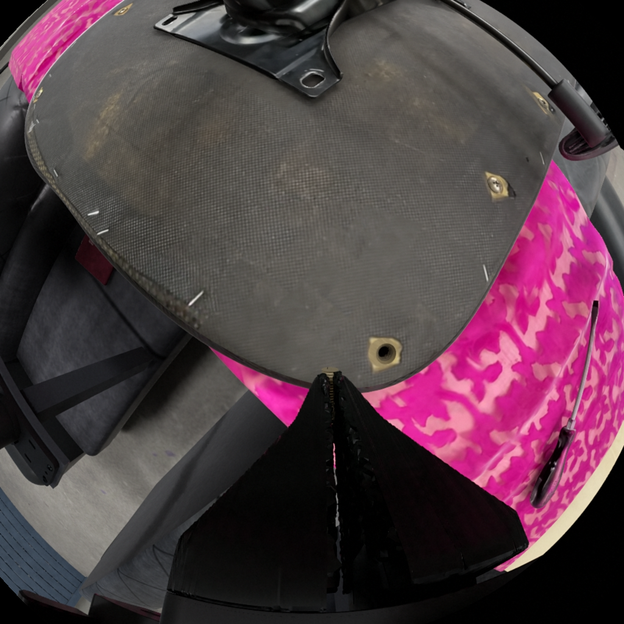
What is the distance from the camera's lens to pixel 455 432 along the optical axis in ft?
0.66

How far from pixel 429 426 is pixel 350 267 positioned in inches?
6.36

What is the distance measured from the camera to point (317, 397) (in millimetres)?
76

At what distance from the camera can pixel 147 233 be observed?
12.6cm

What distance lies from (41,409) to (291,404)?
36.3 cm

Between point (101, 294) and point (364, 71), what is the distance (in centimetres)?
73.9

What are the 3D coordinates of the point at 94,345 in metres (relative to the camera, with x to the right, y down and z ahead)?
(-0.578, 0.090, 0.592)

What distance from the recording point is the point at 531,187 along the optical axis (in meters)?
0.13

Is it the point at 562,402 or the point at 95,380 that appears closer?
the point at 562,402

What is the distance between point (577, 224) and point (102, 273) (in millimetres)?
896

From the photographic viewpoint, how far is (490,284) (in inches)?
5.31

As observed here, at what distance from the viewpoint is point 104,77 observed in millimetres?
119

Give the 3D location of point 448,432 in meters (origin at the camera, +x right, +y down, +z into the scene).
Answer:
(0.116, 0.102, 0.204)

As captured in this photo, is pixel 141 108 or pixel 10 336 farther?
pixel 10 336

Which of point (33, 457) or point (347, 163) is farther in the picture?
point (33, 457)

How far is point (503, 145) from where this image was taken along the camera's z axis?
130mm

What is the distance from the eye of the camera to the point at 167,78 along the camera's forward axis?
12.3cm
